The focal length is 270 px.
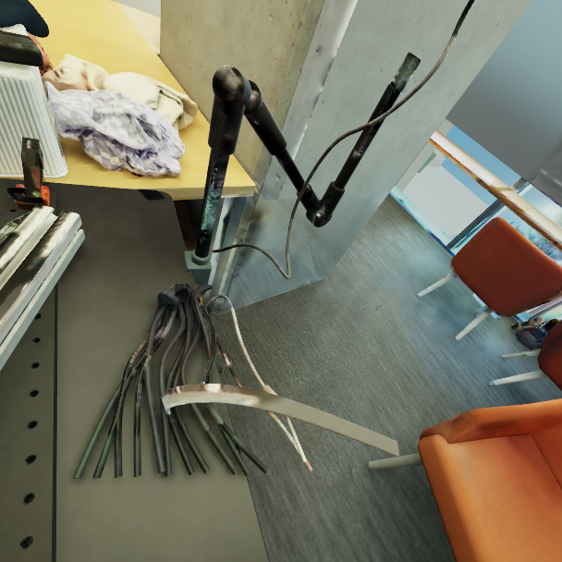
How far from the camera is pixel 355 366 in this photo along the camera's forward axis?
138.6 centimetres

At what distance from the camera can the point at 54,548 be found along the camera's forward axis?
199 mm

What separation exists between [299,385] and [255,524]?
102.7 cm

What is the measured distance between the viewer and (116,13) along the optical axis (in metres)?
1.189

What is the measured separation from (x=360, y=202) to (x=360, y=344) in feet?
2.564

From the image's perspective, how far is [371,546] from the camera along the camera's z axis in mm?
931

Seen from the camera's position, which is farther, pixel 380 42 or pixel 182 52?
pixel 182 52

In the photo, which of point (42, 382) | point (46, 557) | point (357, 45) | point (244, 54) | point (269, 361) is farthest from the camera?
point (269, 361)

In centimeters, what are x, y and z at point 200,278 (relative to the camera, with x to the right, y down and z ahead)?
(-11.3, -0.2, 40.8)

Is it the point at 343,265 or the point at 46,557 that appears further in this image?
the point at 343,265

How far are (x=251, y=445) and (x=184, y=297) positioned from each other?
90.8 cm

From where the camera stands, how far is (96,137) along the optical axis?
1.843ft

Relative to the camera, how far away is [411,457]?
3.170 ft

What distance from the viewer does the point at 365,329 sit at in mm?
1571

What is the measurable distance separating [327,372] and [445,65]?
1.255 metres

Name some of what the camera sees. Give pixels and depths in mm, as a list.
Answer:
- chair (500, 255): 1389 mm
- purple patterned cloth (116, 118): 570 mm

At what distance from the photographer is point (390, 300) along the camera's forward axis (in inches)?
71.37

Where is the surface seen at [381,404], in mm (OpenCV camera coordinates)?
(515, 621, 1296)
